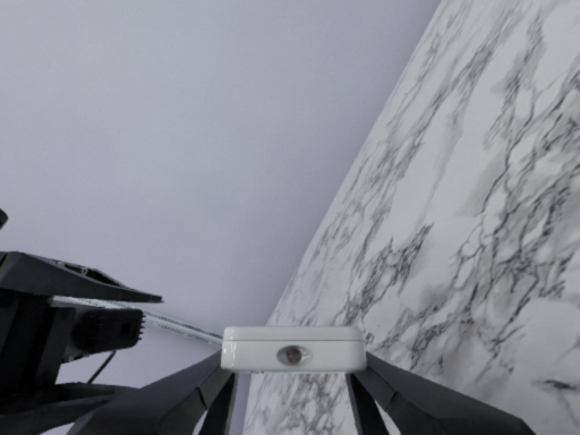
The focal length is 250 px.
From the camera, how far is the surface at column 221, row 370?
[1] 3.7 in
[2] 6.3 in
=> [1] 3.7 in
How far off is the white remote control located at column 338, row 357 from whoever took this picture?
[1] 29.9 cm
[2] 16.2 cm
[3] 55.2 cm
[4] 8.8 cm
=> [4] 8.8 cm
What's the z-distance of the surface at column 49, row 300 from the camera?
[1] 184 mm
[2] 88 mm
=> [1] 184 mm
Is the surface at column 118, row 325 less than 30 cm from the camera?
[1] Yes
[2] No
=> [1] Yes
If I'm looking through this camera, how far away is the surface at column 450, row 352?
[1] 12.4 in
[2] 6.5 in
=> [2] 6.5 in
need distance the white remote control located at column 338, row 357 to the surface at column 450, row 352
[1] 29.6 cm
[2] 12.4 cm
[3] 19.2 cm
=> [2] 12.4 cm
